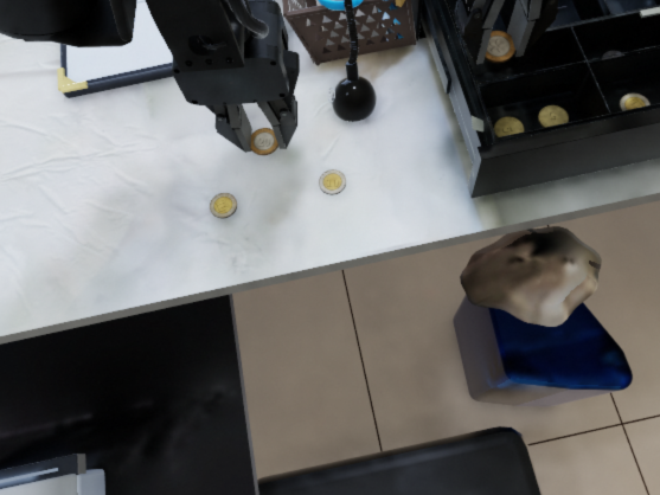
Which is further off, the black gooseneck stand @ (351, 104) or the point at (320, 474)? The point at (320, 474).
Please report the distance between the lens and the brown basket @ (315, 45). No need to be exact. ~21 in.
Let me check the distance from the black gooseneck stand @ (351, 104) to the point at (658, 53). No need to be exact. ~11 in.
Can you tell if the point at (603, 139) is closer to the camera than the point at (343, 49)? Yep.
